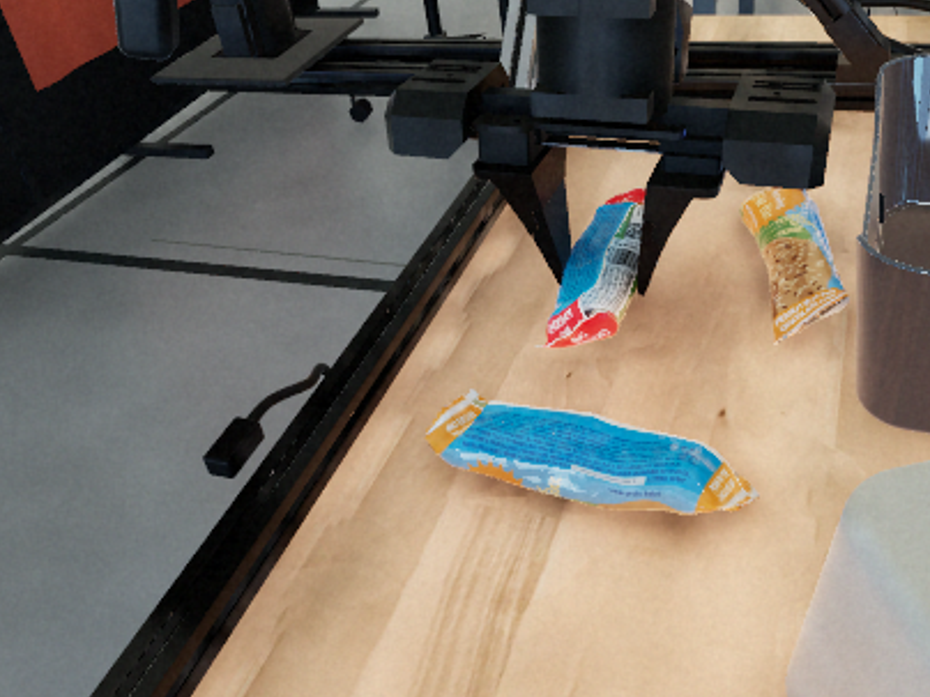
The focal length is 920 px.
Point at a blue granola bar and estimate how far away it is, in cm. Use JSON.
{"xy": [530, 452], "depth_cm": 35.0}
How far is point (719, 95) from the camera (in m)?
0.629
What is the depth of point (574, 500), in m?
0.350
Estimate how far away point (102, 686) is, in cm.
29.0
